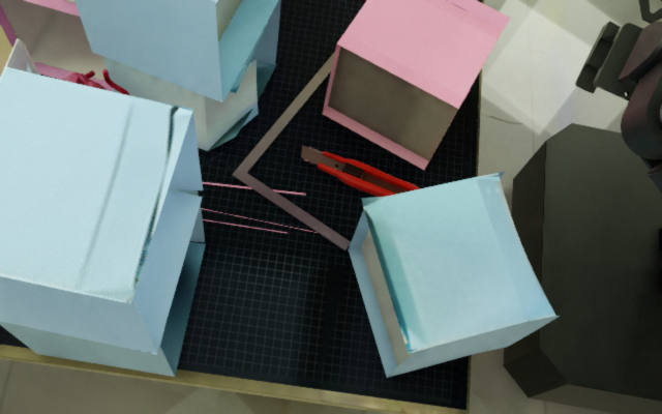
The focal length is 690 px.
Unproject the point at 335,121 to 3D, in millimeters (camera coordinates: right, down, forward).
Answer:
(6, -112, 906)

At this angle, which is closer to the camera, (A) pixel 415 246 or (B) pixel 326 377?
(A) pixel 415 246

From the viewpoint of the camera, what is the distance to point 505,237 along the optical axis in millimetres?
700

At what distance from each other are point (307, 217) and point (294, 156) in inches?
3.42

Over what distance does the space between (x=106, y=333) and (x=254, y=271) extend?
26.4 cm

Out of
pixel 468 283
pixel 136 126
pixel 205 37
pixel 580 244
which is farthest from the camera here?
pixel 580 244

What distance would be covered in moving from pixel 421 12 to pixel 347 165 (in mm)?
202

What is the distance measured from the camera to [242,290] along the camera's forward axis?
2.635 ft

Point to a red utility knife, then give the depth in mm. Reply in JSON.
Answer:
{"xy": [368, 174], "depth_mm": 871}

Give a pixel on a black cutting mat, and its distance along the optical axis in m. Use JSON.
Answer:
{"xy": [317, 320], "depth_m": 0.800}

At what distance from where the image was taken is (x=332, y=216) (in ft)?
2.797

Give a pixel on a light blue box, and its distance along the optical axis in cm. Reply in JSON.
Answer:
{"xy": [413, 247], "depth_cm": 68.0}

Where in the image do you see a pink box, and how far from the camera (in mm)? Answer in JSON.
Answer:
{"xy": [404, 96], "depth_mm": 809}

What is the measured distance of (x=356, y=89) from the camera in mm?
847

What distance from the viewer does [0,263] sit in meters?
0.467

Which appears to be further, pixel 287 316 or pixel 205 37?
pixel 287 316

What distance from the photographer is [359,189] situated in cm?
86.5

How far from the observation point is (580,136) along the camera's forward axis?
1.599 meters

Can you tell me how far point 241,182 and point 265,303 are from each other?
0.157 m

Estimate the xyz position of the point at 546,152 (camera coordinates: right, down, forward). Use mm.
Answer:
(491, -124, 1570)

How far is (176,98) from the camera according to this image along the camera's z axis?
77.4cm
